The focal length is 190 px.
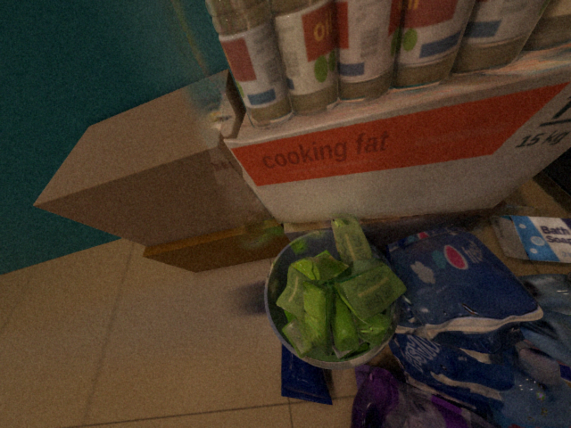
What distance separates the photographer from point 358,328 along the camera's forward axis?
0.24 m

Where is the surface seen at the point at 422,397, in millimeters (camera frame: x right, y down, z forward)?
(212, 284, 291)

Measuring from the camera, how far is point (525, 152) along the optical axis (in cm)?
19.7

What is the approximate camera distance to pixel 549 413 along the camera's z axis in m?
0.23

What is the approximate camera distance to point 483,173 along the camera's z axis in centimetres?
22.4

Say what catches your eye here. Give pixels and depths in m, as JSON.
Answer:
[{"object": "white carton", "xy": [302, 168], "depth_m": 0.223}, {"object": "dark blue bag", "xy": [474, 304], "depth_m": 0.215}, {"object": "brown carton", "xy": [206, 257], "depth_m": 0.494}]

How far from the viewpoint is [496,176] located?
0.752 ft

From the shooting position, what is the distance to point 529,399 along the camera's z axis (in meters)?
0.23

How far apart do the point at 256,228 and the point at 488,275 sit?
349mm

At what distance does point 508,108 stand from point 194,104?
36.5 centimetres

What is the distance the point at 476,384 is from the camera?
262 mm

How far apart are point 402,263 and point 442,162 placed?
141 millimetres

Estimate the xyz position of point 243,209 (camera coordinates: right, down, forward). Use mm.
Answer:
(-79, -8, 352)

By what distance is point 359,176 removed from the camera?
233 millimetres

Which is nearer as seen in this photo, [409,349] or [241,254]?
[409,349]

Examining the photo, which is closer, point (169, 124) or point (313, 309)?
point (313, 309)

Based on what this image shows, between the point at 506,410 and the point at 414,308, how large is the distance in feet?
0.66

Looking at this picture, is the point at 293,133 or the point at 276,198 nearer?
the point at 293,133
